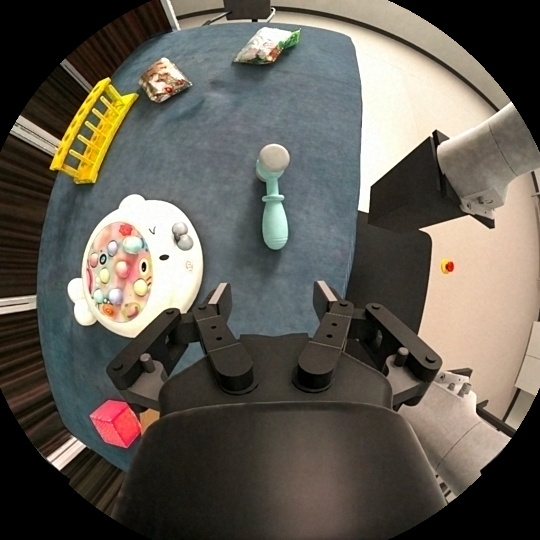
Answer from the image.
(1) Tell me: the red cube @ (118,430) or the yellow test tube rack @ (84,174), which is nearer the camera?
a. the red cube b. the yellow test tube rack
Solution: a
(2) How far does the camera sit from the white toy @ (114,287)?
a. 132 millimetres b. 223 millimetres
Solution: b
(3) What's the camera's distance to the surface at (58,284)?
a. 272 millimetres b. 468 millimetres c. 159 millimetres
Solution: a
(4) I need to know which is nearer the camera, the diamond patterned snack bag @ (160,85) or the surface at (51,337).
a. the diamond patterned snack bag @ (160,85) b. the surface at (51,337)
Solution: a
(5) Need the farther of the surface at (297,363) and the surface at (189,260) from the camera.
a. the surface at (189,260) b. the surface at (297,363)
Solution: a
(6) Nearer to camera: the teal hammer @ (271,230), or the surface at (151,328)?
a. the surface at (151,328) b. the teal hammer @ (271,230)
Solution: a
